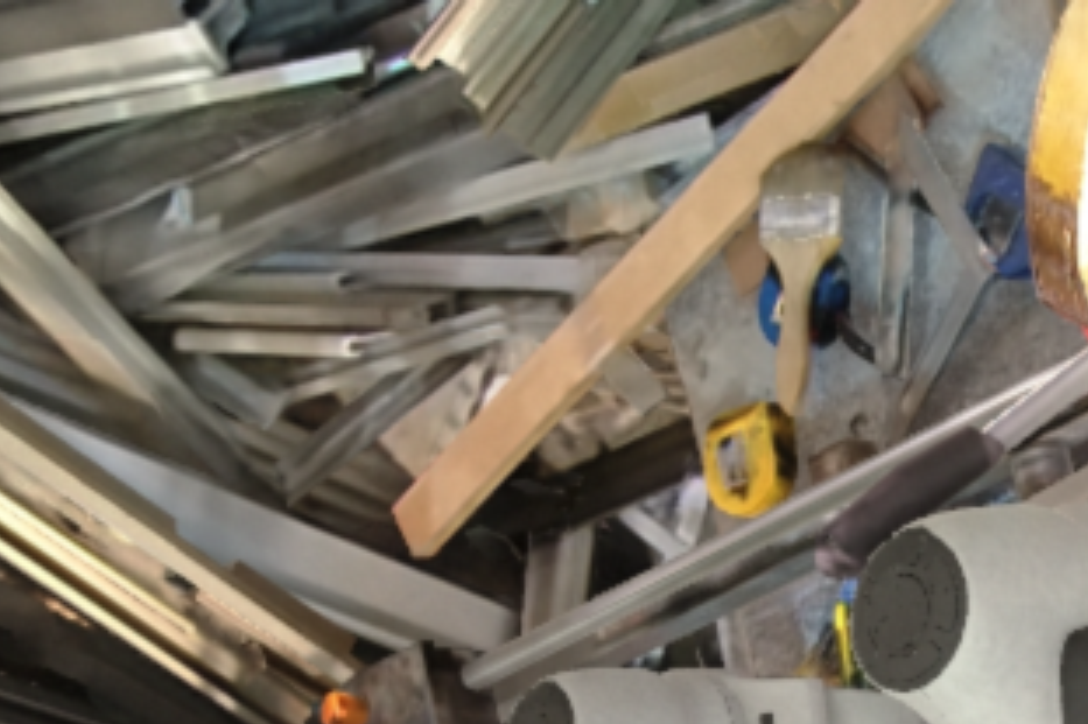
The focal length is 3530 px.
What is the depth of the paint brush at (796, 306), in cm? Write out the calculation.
True size ≈ 19.0 cm
Endpoints: (791, 415), (804, 140)
Size in the image = sqrt((804 - 791)^2 + (415 - 140)^2) = 275 px
Depth = focal length * true size / size in the image = 3530 * 19.0 / 275 = 243.9 cm
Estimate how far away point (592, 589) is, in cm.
304.3
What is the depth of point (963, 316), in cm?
230.7
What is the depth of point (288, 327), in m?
2.760
